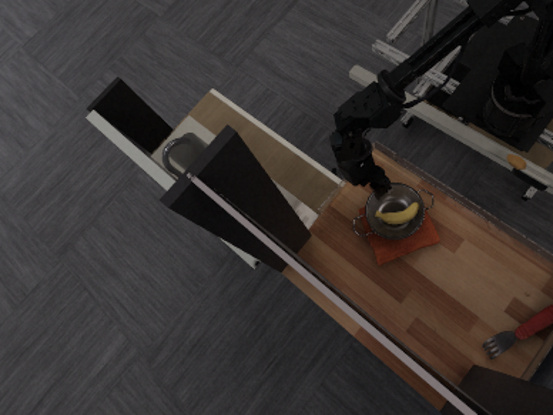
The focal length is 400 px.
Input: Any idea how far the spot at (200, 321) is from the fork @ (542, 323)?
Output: 103 cm
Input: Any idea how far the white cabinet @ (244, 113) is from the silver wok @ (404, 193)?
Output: 47 cm
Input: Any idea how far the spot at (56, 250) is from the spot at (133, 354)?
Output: 52 cm
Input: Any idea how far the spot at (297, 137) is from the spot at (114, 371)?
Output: 100 cm
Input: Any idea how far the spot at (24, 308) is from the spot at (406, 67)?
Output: 160 cm
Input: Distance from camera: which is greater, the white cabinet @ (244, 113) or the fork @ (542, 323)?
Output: The white cabinet
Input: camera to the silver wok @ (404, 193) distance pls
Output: 69 cm
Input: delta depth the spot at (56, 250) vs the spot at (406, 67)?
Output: 112 cm
